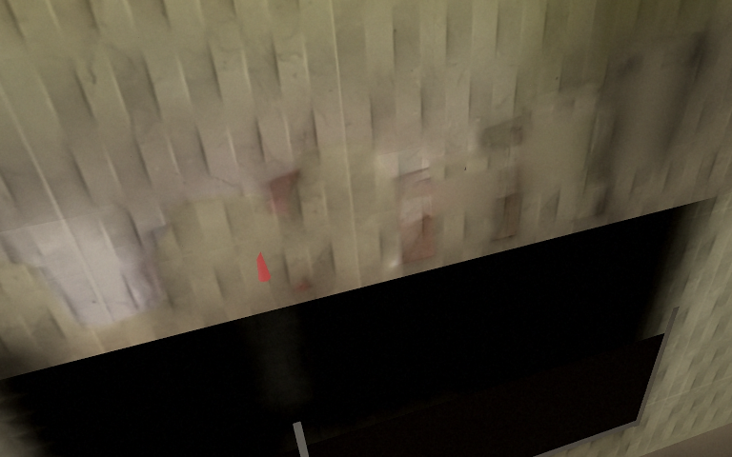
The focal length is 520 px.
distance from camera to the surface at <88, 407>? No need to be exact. 30 inches
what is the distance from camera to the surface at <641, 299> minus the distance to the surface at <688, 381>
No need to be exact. -9 inches
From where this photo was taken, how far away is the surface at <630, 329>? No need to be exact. 43 inches
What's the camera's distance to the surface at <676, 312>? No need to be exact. 43 inches
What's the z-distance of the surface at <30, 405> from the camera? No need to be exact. 29 inches
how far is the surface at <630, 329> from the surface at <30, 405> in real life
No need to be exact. 43 inches
